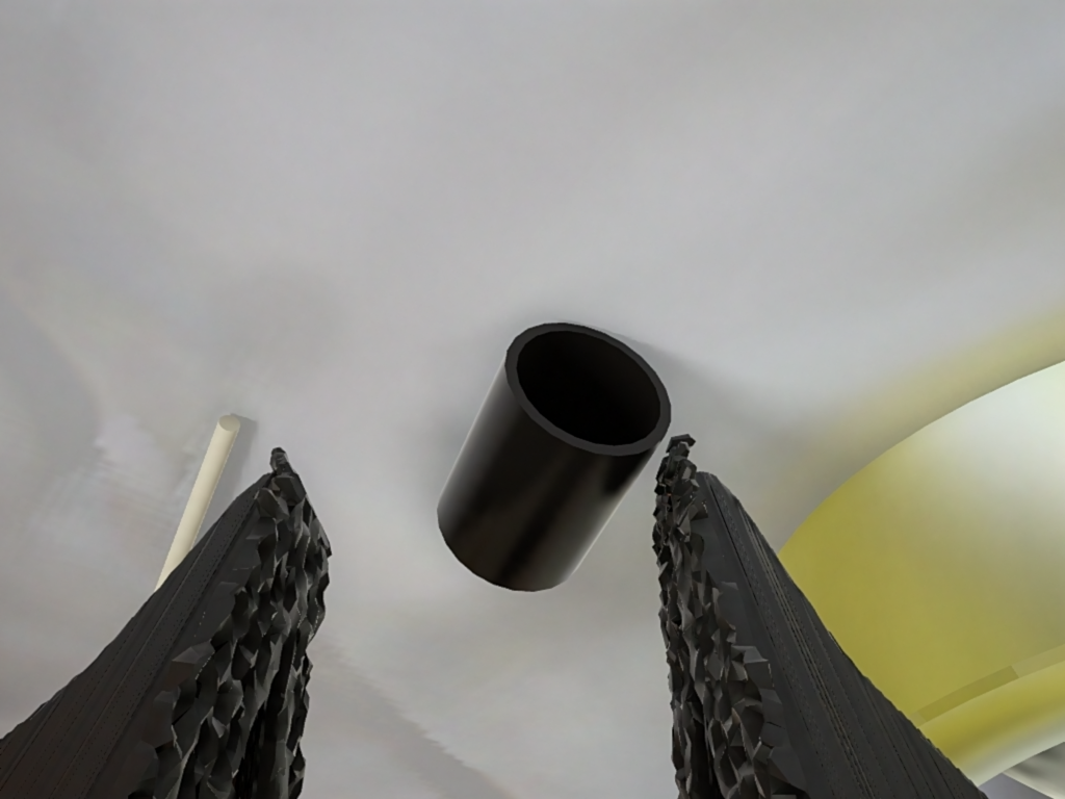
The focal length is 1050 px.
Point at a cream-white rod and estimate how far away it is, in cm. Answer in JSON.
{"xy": [218, 447], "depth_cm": 12.0}
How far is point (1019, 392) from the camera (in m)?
0.12
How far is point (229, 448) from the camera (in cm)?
12.1
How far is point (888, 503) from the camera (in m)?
0.12
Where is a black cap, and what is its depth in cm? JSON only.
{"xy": [567, 444], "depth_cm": 9.9}
